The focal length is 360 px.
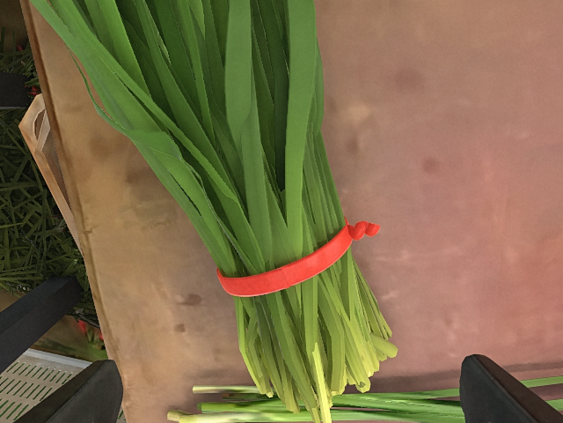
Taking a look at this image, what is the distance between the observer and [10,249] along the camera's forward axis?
54.3 cm

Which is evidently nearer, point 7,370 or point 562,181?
point 562,181

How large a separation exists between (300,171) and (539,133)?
155 millimetres

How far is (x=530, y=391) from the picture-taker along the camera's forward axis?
0.254 ft

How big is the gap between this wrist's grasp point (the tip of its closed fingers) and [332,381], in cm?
10.2

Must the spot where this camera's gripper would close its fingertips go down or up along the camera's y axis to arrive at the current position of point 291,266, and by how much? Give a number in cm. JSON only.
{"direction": "up", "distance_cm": 1.9}

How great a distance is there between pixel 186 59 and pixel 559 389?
0.32m

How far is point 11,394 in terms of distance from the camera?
58.8 cm

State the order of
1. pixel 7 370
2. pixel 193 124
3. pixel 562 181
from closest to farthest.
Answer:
pixel 193 124, pixel 562 181, pixel 7 370

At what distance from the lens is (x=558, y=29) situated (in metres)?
0.19

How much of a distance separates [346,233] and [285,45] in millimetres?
92

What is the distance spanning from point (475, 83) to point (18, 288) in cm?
68.7

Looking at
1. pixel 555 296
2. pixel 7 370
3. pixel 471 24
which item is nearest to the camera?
pixel 471 24

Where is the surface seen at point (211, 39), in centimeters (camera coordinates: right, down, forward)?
(-2.8, -6.9, 14.2)

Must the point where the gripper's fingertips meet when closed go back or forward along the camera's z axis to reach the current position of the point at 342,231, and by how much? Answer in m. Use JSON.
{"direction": "forward", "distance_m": 0.079}

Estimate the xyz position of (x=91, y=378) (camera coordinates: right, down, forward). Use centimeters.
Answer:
(-4.6, 4.0, 8.6)

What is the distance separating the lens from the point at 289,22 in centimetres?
13.4

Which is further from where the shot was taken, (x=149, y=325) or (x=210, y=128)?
(x=149, y=325)

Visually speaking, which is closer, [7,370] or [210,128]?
[210,128]

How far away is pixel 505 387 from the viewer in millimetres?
79

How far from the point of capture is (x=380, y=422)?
265mm

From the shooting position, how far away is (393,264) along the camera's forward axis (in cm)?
23.1

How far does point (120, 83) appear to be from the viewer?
150 millimetres

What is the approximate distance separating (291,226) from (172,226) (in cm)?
9.8

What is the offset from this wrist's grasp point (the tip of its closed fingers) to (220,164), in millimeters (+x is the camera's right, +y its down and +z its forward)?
(-28, -64, 52)

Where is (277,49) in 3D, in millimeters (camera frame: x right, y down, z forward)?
(-2, -66, 145)

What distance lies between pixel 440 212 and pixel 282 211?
0.375 ft
